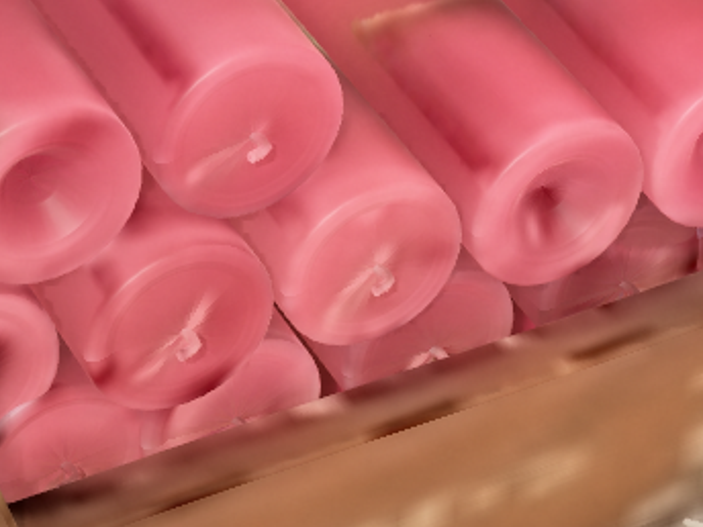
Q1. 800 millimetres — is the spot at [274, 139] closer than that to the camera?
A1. yep

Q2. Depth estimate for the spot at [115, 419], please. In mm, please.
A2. approximately 551 millimetres

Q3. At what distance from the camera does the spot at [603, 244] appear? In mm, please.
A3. approximately 572 millimetres

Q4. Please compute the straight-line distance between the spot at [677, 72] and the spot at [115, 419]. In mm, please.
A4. approximately 117 millimetres

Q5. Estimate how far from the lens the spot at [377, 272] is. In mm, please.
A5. approximately 548 millimetres

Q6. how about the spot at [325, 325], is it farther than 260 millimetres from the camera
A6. yep

